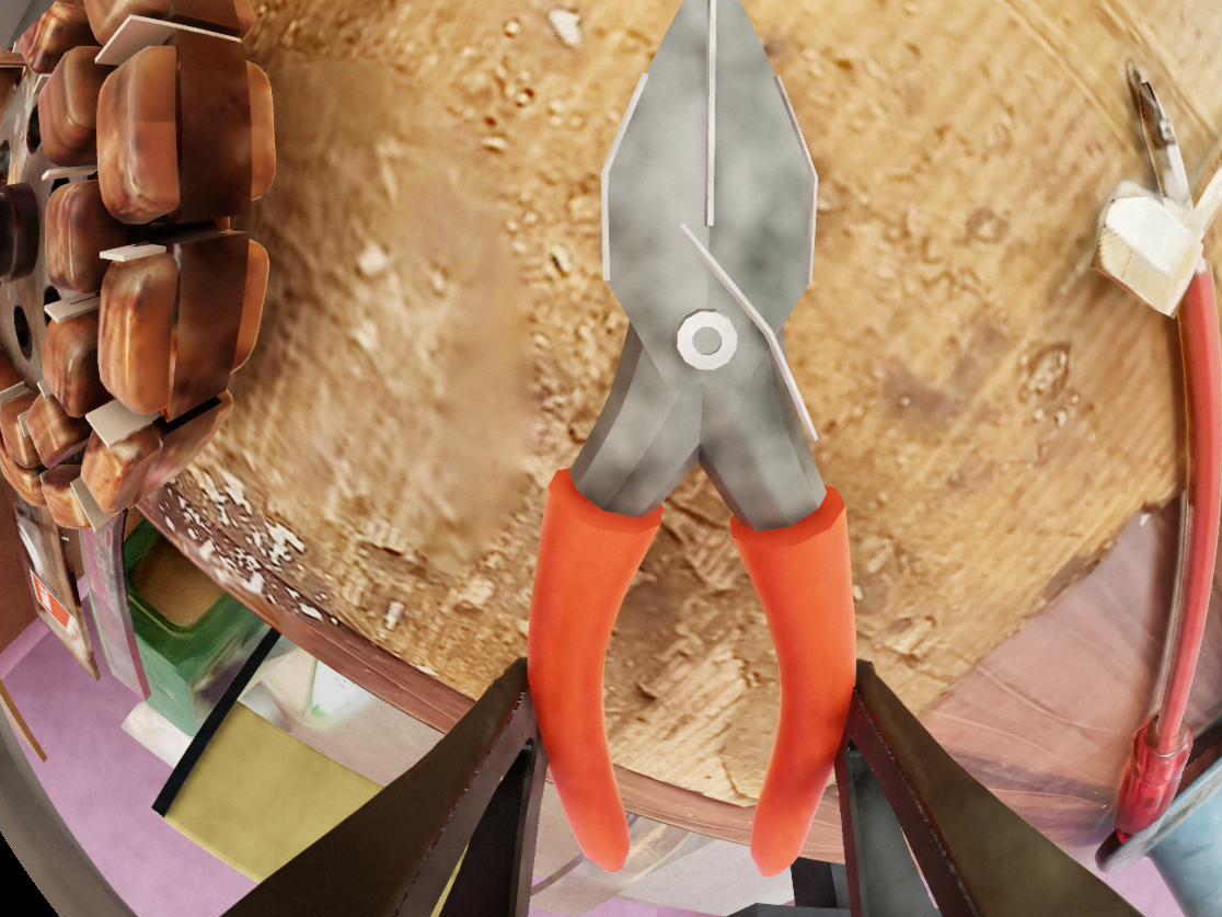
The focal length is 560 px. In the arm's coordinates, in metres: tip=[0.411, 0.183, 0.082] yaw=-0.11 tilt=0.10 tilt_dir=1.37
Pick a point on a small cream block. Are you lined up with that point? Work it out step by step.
Small cream block: at (1134, 230)
Where the gripper would land: (690, 568)
Gap right in the picture: about 0.089 m
Gap up in the picture: about 0.083 m
Picture right, in the arm's axes = (cos(yaw), sin(yaw)) = (cos(-0.11), sin(-0.11)) = (0.994, -0.110)
Picture up, in the arm's axes = (-sin(yaw), cos(yaw)) = (0.110, 0.994)
Move = gap right * picture right + gap up * picture up = 0.089 * (0.994, -0.110) + 0.083 * (0.110, 0.994) = (0.098, 0.073) m
Target = tip + move = (0.411, 0.183) + (0.098, 0.073) = (0.509, 0.256) m
Distance to move = sqrt(0.098^2 + 0.073^2) = 0.122 m
Lined up (within 0.02 m)? 0.122 >= 0.02, so no
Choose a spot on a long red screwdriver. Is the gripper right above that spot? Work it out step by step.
Long red screwdriver: at (1196, 314)
Where the gripper would land: (690, 568)
Gap right in the picture: about 0.120 m
Gap up in the picture: about 0.068 m
Picture right, in the arm's axes = (cos(yaw), sin(yaw)) = (cos(-0.11), sin(-0.11)) = (0.994, -0.110)
Picture up, in the arm's axes = (-sin(yaw), cos(yaw)) = (0.110, 0.994)
Move = gap right * picture right + gap up * picture up = 0.120 * (0.994, -0.110) + 0.068 * (0.110, 0.994) = (0.127, 0.054) m
Target = tip + move = (0.411, 0.183) + (0.127, 0.054) = (0.538, 0.237) m
Distance to move = sqrt(0.127^2 + 0.054^2) = 0.138 m
Lined up (within 0.02 m)? 0.138 >= 0.02, so no
